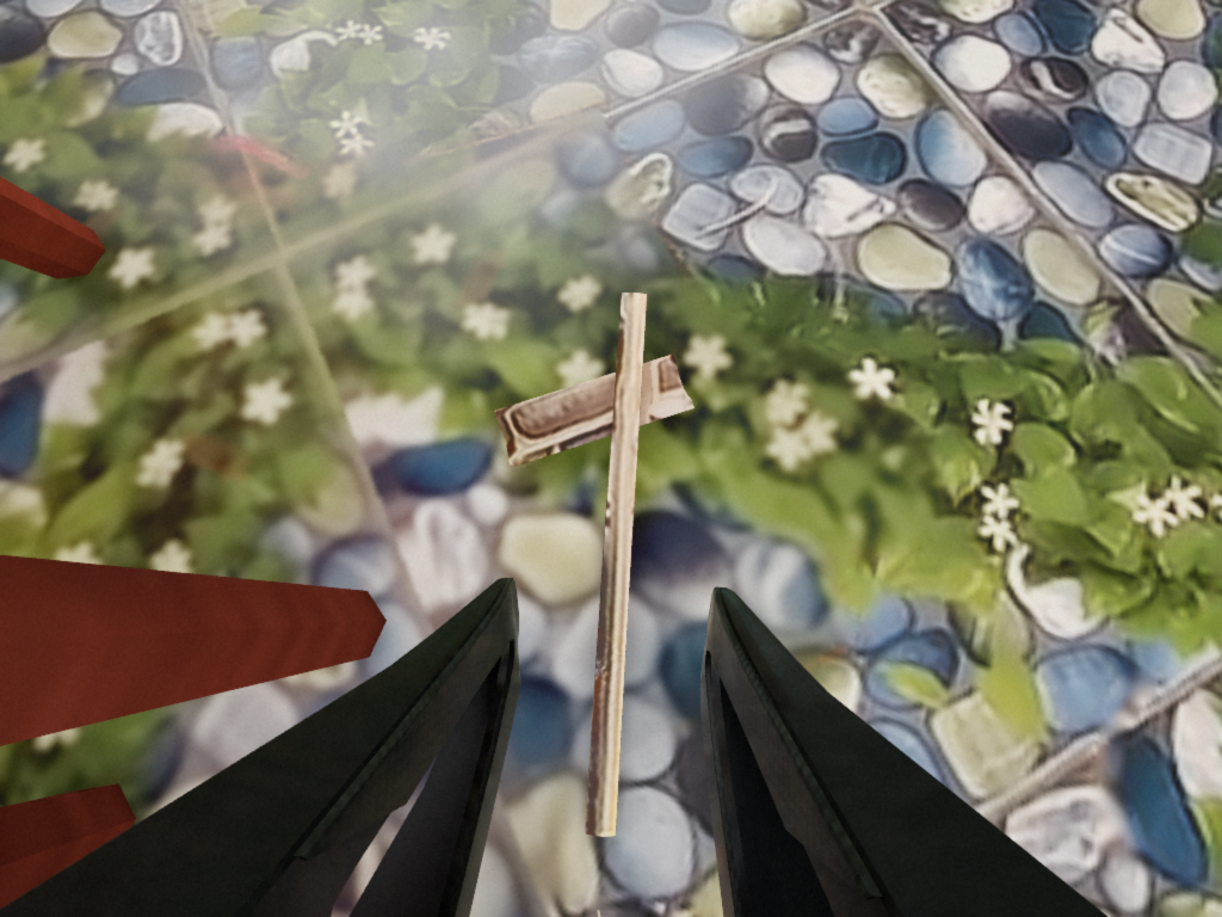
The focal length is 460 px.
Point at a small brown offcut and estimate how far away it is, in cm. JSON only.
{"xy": [556, 418], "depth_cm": 22.8}
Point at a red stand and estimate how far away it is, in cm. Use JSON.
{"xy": [98, 651], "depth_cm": 10.9}
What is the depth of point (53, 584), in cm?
10.8
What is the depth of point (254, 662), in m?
0.152
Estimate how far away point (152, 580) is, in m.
0.129
